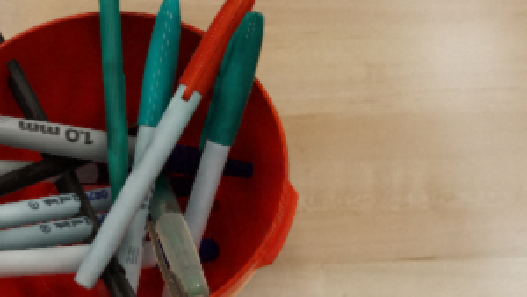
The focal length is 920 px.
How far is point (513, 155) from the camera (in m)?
0.449
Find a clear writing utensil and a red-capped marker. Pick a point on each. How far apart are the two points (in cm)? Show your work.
Clear writing utensil: at (164, 215), depth: about 35.8 cm
Red-capped marker: at (129, 195), depth: about 35.1 cm
Gap in the image plane: about 1.5 cm
Depth gap = 35.8 - 35.1 = 0.7 cm
Distance = sqrt(gap in the image plane^2 + depth gap^2) = sqrt(1.5^2 + 0.7^2) = 1.7 cm
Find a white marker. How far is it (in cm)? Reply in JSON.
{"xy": [27, 257], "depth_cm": 34.0}
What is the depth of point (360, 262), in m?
0.427
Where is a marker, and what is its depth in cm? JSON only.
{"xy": [4, 217], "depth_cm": 34.7}
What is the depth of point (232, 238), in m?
0.421
